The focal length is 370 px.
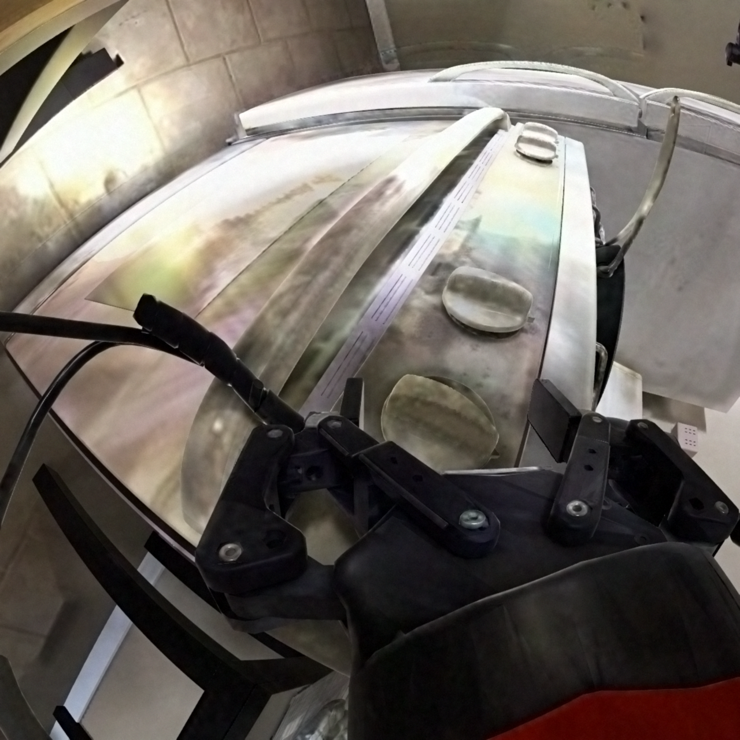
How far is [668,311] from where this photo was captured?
663 mm

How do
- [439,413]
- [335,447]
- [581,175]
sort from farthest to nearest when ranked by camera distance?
[581,175], [439,413], [335,447]

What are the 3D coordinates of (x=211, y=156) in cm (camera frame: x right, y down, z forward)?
(-40.2, -54.3, 77.5)

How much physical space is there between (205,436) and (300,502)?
49 millimetres

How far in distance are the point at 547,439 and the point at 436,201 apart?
10.51 inches

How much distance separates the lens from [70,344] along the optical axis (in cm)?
29.9

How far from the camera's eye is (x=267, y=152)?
2.067 feet

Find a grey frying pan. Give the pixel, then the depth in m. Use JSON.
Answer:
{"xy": [609, 310], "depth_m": 0.284}

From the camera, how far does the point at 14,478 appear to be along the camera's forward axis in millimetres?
68

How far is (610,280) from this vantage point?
28.8 cm

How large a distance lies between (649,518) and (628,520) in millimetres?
37

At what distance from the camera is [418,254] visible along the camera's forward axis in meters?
0.273

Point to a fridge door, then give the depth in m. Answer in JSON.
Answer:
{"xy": [340, 102], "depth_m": 0.673}

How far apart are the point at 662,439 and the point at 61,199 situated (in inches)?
37.54

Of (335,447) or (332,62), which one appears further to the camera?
(332,62)

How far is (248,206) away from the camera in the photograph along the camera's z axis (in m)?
0.415

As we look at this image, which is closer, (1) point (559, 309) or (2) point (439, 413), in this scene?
(2) point (439, 413)

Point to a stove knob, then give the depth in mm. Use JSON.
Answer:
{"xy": [476, 300], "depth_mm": 208}

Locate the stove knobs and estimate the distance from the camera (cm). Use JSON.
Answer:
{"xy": [541, 148], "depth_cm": 38.6}

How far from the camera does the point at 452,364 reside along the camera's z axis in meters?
0.198

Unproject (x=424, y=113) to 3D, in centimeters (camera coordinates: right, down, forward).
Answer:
(11.0, -52.5, 62.5)
